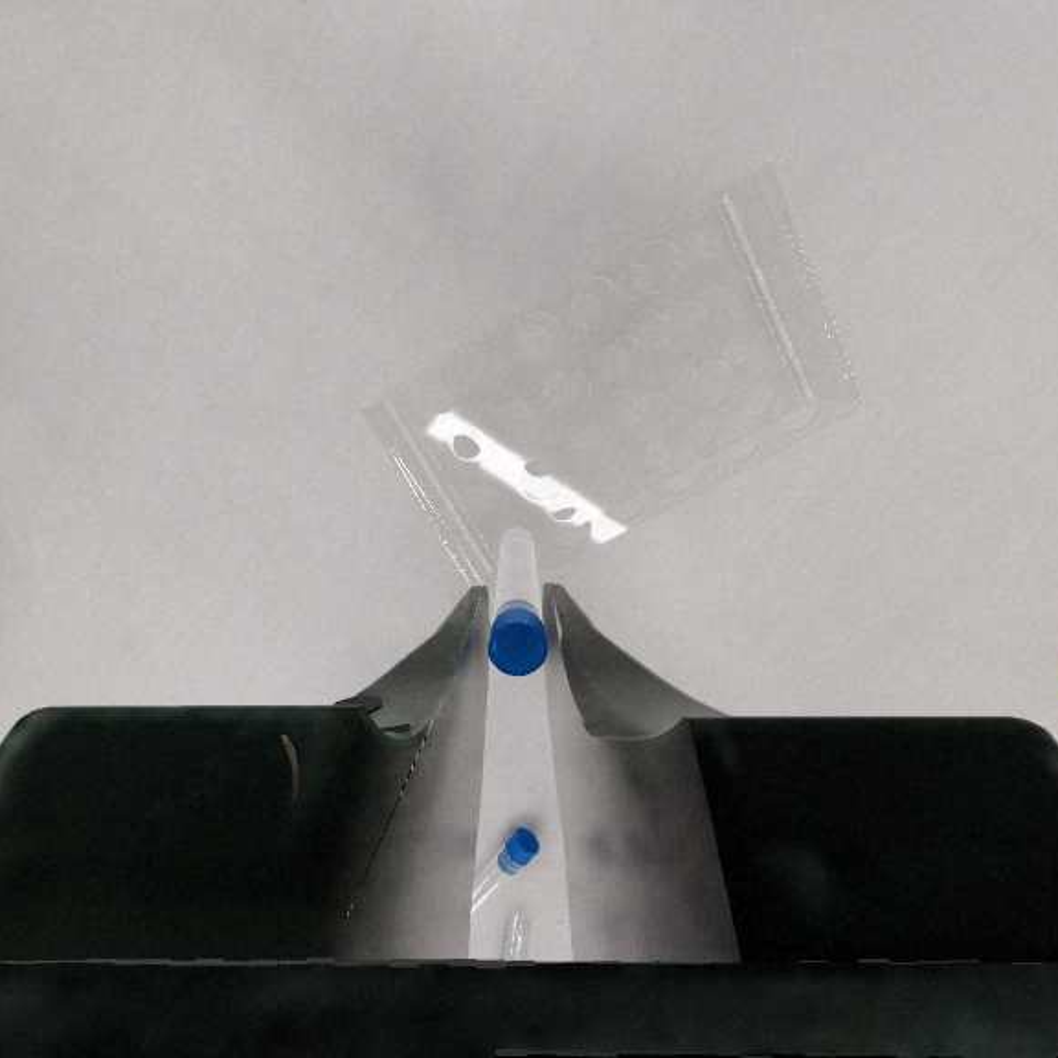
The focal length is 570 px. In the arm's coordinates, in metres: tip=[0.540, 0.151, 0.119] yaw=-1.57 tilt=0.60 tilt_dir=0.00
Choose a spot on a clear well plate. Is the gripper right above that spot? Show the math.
Clear well plate: at (596, 403)
Where the gripper would land: (516, 534)
Offset right in the image ~ 0.024 m
Offset up in the image ~ 0.040 m
Image right, in the arm's axes = (cos(yaw), sin(yaw)) = (cos(-1.57), sin(-1.57)) = (0.001, -1.000)
Image up, in the arm's axes = (-sin(yaw), cos(yaw)) = (1.000, 0.001)
Move = offset right * image right + offset up * image up = 0.024 * (0.001, -1.000) + 0.040 * (1.000, 0.001) = (0.040, -0.024) m
New position = tip + move = (0.540, 0.151) + (0.040, -0.024) = (0.580, 0.127) m
Distance to move = sqrt(0.040**2 + (-0.024)**2) = 0.047 m
Lined up (within 0.02 m)? 0.047 >= 0.02, so no
